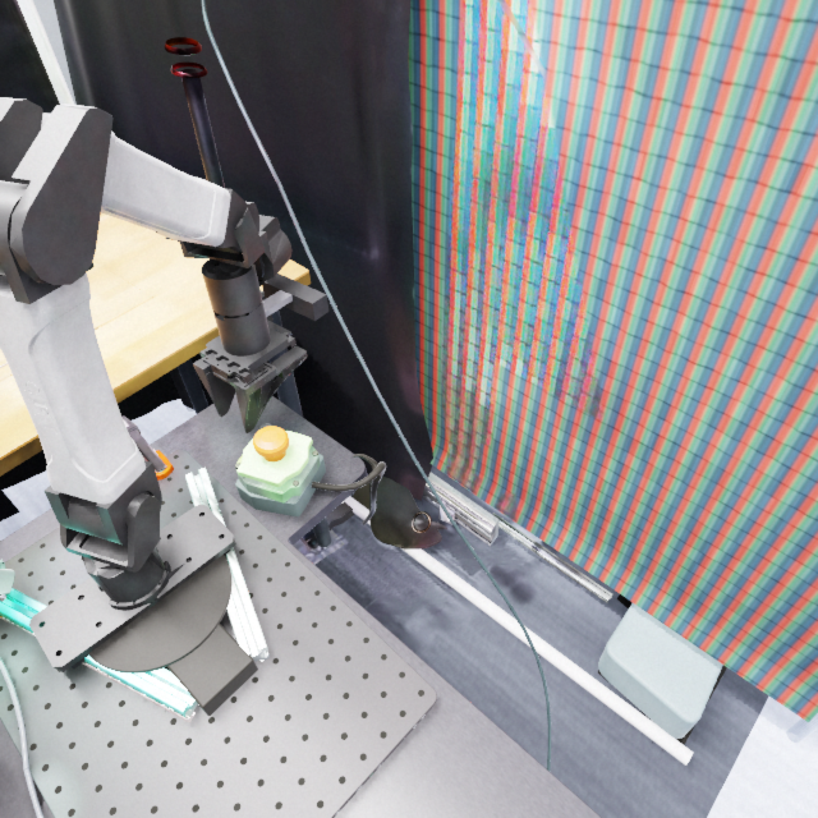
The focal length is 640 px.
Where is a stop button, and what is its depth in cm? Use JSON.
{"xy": [288, 467], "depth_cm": 74.5}
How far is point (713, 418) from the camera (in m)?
1.014
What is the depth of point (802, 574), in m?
1.061
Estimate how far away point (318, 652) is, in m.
0.643
